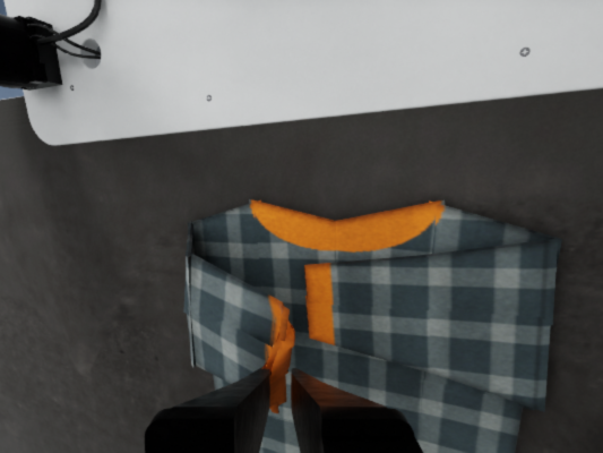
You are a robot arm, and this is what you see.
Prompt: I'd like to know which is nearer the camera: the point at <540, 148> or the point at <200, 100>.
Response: The point at <540, 148>.

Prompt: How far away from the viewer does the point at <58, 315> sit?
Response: 15.1 inches.

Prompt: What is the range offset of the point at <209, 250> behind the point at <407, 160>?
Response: 2.4 inches.

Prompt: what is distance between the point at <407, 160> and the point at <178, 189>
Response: 8.0 inches.

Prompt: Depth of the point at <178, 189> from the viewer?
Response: 11.4 inches.

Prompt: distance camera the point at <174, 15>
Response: 9.9 inches.

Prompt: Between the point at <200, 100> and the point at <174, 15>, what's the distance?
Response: 2.8 inches.

